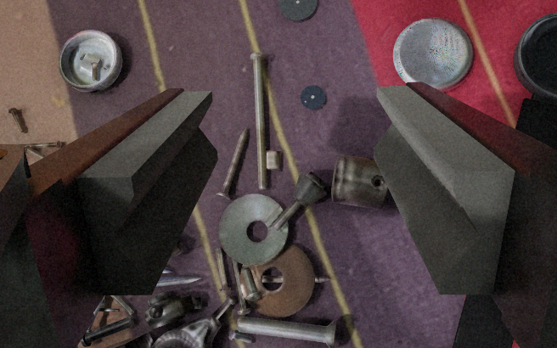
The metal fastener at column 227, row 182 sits 18.0 cm from the camera.
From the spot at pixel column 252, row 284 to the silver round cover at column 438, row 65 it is 11.5 cm.
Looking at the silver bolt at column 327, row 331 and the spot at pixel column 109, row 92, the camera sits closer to the silver bolt at column 327, row 331.
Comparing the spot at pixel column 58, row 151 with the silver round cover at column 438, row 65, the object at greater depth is the silver round cover at column 438, row 65.
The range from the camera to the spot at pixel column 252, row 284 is 16.8 cm.
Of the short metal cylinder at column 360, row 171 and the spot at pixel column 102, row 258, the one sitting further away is the short metal cylinder at column 360, row 171.
